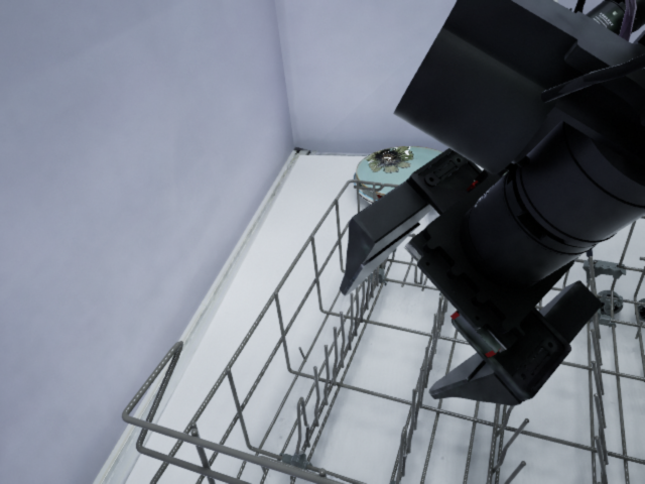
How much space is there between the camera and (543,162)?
0.234 m

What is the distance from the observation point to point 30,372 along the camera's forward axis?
1.626ft

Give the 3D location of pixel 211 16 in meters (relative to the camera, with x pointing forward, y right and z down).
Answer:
(0.805, -0.173, -0.351)

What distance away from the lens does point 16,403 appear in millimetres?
482

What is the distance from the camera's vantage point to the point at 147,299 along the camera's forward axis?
68.3cm

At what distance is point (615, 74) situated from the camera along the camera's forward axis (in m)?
0.183

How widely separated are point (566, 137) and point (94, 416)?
575 mm

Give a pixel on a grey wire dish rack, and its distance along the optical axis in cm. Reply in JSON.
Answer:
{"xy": [612, 304], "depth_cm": 68.2}

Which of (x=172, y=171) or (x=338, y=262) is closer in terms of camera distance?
(x=172, y=171)

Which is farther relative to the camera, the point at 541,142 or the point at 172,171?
the point at 172,171

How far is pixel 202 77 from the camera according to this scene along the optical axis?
789 millimetres

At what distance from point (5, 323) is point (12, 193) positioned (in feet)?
0.383

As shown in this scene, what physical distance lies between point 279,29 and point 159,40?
489 millimetres

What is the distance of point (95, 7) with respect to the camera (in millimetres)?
550

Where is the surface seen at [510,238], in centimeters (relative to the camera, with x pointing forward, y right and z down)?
(26.2, 9.5, -0.2)

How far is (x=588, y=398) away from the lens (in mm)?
612

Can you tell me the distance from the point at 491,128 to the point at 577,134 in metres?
0.035

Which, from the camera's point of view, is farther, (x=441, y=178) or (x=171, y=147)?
(x=171, y=147)
